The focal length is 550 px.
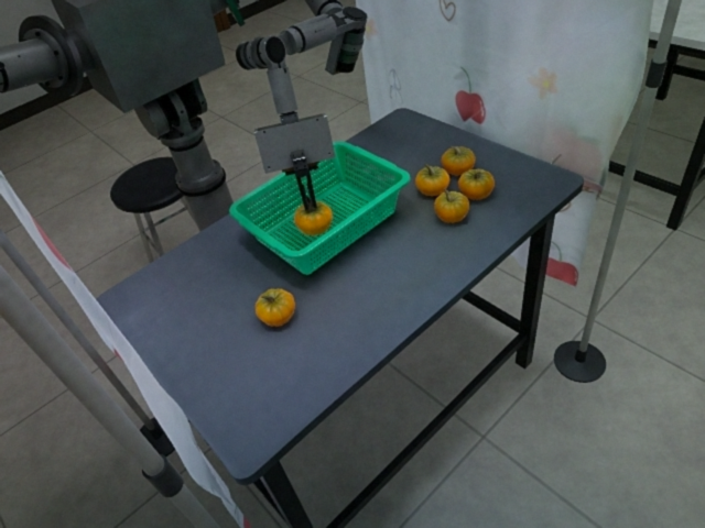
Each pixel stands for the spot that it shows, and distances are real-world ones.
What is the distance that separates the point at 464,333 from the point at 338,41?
111.9 cm

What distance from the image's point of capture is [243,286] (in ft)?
3.883

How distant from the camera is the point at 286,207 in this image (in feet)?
4.308

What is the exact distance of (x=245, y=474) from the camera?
0.879m

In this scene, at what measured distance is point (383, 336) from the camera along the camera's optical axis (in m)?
1.037

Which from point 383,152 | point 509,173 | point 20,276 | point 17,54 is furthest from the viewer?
point 20,276

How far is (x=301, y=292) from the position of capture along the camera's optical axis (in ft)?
3.768

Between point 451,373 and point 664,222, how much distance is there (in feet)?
3.655

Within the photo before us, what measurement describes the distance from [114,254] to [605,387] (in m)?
2.094

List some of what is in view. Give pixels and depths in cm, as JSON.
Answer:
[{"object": "orange pumpkin", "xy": [324, 217], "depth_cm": 111.9}, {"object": "green plastic basket", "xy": [247, 221], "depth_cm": 117.6}]

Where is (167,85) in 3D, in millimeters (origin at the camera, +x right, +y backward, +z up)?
(-443, -1311, 429)

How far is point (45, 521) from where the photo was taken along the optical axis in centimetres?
165.1

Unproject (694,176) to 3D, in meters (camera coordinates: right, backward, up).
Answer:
(1.223, -1.955, 0.313)

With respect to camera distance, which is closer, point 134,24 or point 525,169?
point 134,24

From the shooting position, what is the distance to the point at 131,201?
1975mm

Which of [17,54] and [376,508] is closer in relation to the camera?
[17,54]

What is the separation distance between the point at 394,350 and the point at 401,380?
84.9 cm

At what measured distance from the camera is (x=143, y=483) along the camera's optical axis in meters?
1.695
